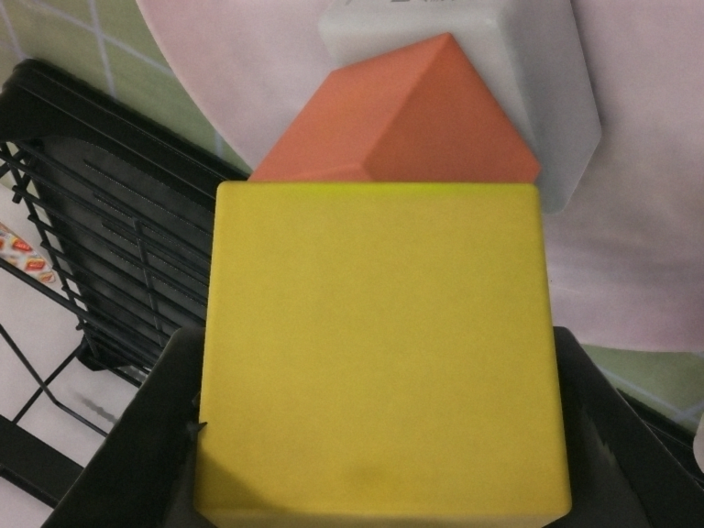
So how far away from us is pixel (x=204, y=70) in this picture? Report lengths in centimetres.
22.8
So how far away from us is pixel (x=497, y=148) in this picture? Report lengths in centimetres.
15.3
So how far away from us is pixel (x=445, y=427) in this picture? Report lengths in centimetres.
7.4
So how far away from us is the black dish rack near (x=111, y=210) in this picture? Report lengths in centimetres.
36.9
